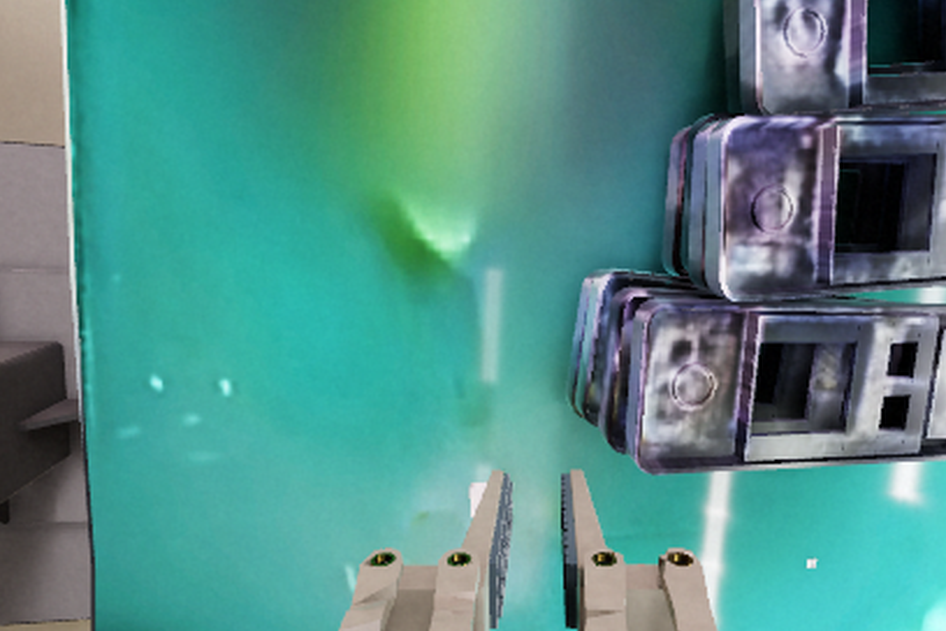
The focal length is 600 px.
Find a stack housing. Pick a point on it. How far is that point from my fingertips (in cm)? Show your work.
Where the fingertips would meet: pixel (537, 503), depth ≈ 20.5 cm
Stack housing: pixel (784, 182), depth ≈ 19.0 cm
Ahead = object depth - fingertip depth = 19.0 - 20.5 = -1.5 cm
Right of the fingertips ≈ 7.9 cm
Down from the fingertips ≈ -10.6 cm
Distance = √(ahead² + right² + down²) = √((-1.5)² + 7.9² + (-10.6)²) = 13.3 cm
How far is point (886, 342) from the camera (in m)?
0.20
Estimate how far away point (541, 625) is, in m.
0.25
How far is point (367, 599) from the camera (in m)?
0.13
